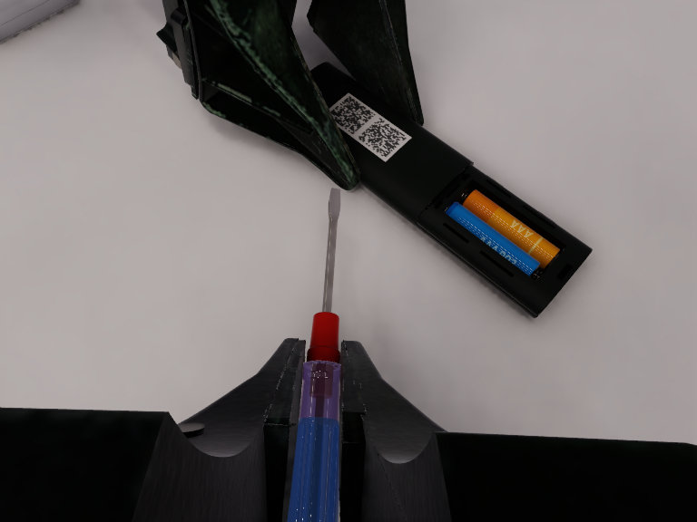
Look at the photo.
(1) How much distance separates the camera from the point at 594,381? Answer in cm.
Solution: 18.8
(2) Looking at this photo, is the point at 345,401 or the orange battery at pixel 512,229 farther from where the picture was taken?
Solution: orange battery at pixel 512,229
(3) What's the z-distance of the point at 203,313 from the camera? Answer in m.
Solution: 0.202
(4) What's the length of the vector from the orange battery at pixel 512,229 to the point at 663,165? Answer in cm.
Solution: 9.0
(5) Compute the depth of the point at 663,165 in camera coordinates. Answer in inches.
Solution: 9.0
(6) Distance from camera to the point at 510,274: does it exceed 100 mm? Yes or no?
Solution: yes
